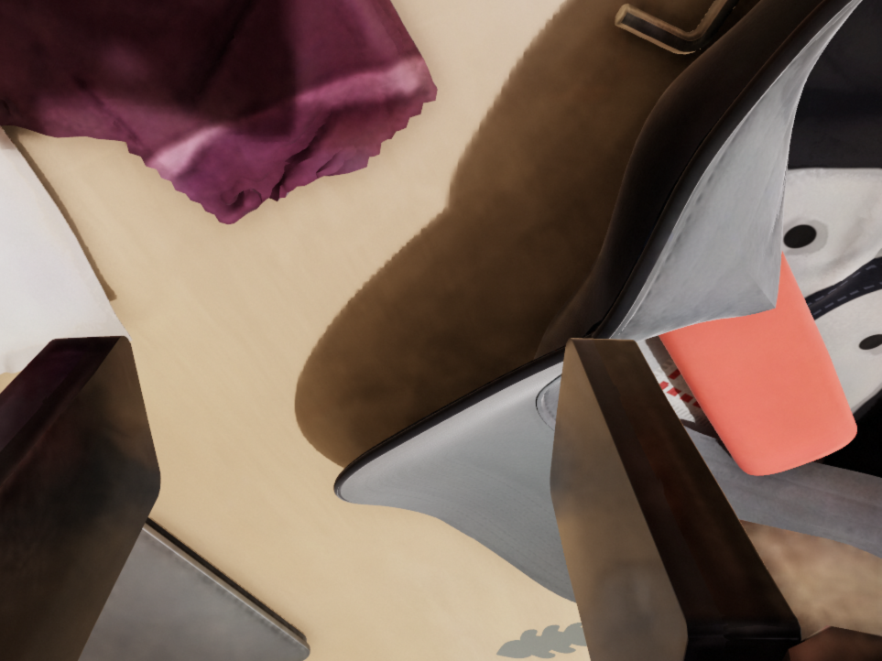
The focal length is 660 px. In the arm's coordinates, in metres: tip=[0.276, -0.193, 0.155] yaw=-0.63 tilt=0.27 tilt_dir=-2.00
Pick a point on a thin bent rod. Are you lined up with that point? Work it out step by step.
Thin bent rod: at (724, 2)
Where the gripper would land: (357, 91)
Error right in the picture ≈ 0.078 m
Error up in the picture ≈ 0.017 m
Picture right, in the arm's axes = (cos(yaw), sin(yaw)) = (cos(-0.63), sin(-0.63)) = (0.808, -0.589)
Picture up, in the arm's axes = (-sin(yaw), cos(yaw)) = (0.589, 0.808)
Move = error right · picture right + error up · picture up = 0.078 · (0.808, -0.589) + 0.017 · (0.589, 0.808) = (0.073, -0.032) m
Goal = tip + move = (0.276, -0.193) + (0.073, -0.032) = (0.349, -0.225) m
Length of the move = √(0.073² + (-0.032)²) = 0.080 m
Lined up (within 0.02 m)? 0.080 ≥ 0.02, so no
